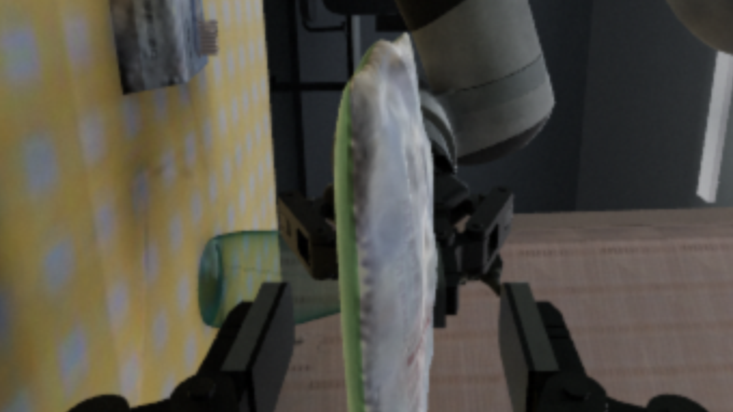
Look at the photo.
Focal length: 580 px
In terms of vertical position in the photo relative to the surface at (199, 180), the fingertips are further down.
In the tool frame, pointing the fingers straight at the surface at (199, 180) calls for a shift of 7.8 inches left and 4.5 inches down.
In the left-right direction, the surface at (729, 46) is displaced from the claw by 10.2 inches right.
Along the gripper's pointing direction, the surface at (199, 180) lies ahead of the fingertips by 14.7 inches.
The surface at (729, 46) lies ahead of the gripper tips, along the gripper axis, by 13.2 inches.
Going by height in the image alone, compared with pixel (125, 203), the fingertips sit lower.
